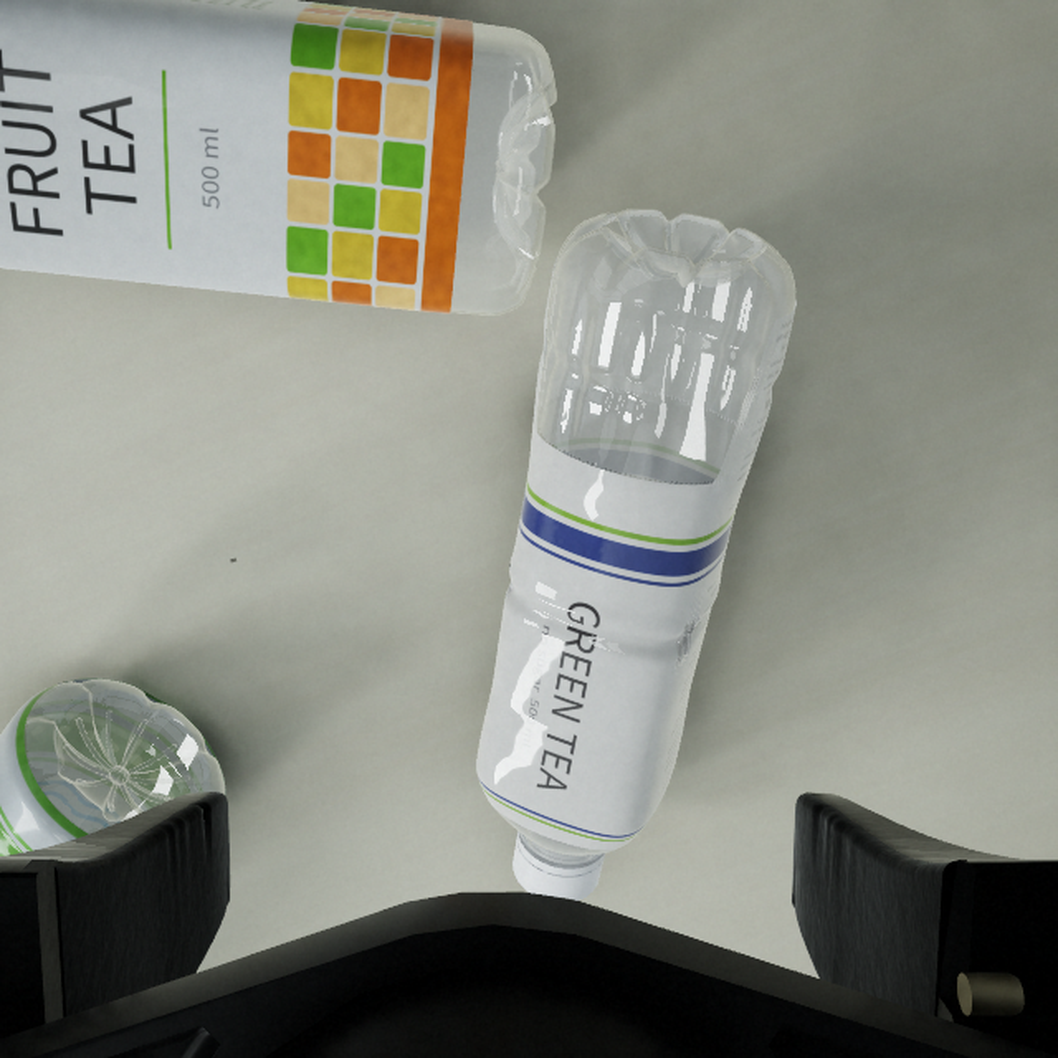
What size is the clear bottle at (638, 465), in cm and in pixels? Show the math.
Physical size: about 19.5 cm
Edge pixels: (559, 862), (689, 213)
Size in pixels = sqrt((689 - 559)^2 + (862 - 213)^2) = 662 px
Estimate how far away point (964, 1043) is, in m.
0.112
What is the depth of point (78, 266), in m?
0.255
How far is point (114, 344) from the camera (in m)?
0.324
